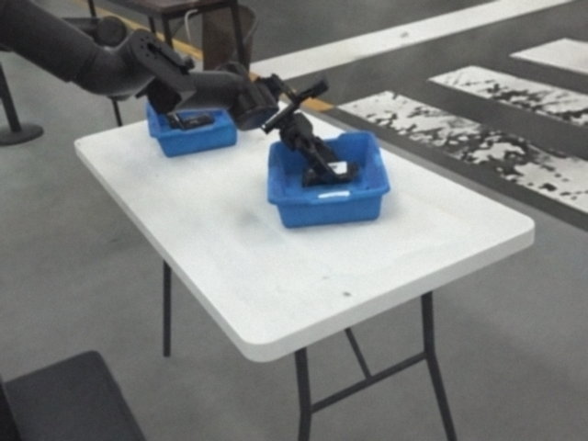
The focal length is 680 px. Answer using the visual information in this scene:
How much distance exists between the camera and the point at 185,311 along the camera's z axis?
2.467m

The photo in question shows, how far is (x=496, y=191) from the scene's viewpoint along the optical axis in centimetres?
303.0

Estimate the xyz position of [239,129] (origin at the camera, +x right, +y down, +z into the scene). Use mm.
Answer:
(-108, -180, 1340)

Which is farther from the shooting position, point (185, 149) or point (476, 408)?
point (476, 408)

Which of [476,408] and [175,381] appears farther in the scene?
[175,381]

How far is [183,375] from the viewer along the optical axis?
7.078 ft

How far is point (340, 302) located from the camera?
111.3 cm

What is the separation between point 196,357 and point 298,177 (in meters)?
0.922

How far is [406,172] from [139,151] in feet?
2.434

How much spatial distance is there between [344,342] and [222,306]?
1140 millimetres

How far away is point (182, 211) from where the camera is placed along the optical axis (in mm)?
1478

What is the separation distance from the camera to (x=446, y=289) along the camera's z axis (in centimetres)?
241.2

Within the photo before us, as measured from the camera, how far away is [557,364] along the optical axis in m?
2.018

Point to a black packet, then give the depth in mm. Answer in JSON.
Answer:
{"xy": [352, 171], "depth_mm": 1504}

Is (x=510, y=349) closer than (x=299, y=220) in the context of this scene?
No

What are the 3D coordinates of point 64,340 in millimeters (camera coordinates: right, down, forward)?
(-806, 422, 2392)

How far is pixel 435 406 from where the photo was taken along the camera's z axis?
1.921m

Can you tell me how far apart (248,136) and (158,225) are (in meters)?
0.505
